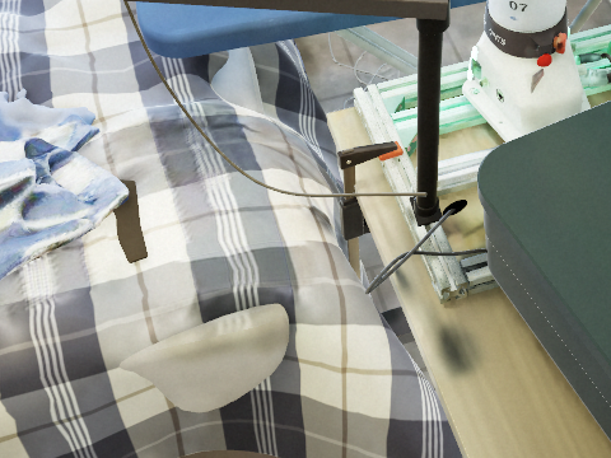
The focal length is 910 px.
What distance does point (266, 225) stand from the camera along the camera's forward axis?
148.9 cm

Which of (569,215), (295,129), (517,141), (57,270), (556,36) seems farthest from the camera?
(295,129)

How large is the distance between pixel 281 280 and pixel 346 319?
0.12m

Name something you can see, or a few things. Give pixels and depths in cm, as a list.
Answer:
- dark brown strip [127, 232]: 147.9 cm

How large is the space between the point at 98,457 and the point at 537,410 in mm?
749

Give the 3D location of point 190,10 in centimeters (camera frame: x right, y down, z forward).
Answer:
(-19.8, -37.6, 158.1)

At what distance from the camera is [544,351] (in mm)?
1196

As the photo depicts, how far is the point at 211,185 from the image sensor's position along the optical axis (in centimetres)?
153.7

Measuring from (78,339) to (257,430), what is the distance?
14.99 inches

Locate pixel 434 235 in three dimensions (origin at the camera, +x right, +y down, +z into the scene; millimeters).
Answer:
(182, 10, 1286)

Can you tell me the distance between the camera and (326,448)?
60.80 inches

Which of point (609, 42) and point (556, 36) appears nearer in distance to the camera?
point (556, 36)

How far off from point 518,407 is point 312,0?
1.850 ft

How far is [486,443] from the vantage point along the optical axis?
1.13m

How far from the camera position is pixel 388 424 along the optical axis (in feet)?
4.79

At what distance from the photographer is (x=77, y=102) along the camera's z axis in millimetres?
1681

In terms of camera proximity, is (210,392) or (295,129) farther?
(295,129)

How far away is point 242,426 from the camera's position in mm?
1599
